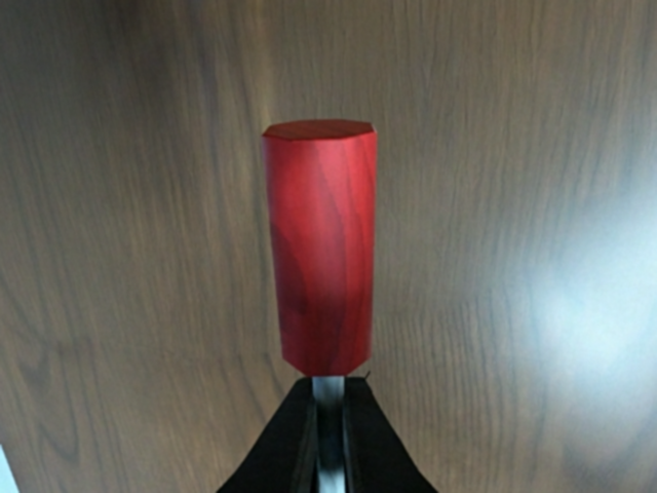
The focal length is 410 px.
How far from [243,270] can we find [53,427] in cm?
29.0

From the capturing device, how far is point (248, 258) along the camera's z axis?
286 millimetres

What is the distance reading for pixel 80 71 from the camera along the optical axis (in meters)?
0.273

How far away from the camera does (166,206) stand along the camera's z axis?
11.42 inches

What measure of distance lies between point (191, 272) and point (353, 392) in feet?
0.805

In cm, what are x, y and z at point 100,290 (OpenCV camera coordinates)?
(-18.4, 3.5, 33.2)

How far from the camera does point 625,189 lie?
0.215 metres

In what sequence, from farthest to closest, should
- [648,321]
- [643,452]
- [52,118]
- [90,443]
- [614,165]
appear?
[90,443], [52,118], [643,452], [648,321], [614,165]

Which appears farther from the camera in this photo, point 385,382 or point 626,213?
point 385,382

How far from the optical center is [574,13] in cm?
19.7

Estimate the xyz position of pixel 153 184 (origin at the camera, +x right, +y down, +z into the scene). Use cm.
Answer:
(-12.2, -4.3, 28.7)

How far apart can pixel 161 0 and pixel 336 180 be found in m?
0.255

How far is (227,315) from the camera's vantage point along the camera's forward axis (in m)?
0.307

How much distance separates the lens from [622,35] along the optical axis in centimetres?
19.5

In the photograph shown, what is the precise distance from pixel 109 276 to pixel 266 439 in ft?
1.004

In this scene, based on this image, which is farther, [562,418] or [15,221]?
[15,221]

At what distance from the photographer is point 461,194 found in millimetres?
236

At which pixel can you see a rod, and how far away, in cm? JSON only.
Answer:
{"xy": [327, 257], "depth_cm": 6.0}
